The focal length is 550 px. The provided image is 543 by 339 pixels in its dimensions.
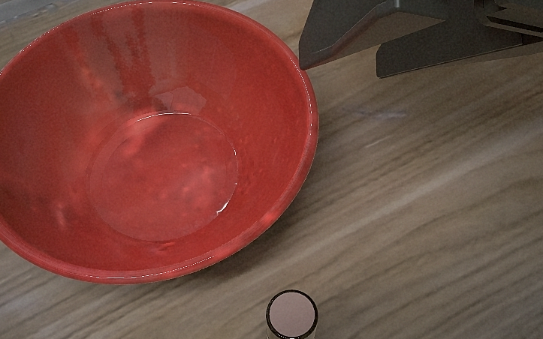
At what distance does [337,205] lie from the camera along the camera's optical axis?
0.29 meters

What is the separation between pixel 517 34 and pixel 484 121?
13.3 cm

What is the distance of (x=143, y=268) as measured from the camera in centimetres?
23.2

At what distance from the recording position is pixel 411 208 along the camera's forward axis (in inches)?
11.45

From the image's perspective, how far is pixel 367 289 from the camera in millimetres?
267

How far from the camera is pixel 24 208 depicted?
0.833 feet

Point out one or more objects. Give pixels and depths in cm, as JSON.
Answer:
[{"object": "red bowl", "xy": [142, 132], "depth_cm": 31.5}, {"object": "lipstick", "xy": [286, 311], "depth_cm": 18.5}]

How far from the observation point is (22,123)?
10.95 inches

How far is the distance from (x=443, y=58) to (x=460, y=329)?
126mm

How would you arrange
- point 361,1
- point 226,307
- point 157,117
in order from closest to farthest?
point 361,1, point 226,307, point 157,117

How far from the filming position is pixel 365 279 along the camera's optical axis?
27.0 cm

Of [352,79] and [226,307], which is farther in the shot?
[352,79]

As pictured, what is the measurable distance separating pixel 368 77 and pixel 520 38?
148 mm

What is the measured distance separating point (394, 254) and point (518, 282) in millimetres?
61

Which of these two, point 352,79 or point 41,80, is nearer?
point 41,80

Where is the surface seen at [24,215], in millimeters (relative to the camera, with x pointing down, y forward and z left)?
(21, 249, 112)

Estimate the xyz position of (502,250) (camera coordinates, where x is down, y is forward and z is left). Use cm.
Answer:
(4.1, 27.7, -11.7)

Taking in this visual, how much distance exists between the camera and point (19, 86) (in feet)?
0.91
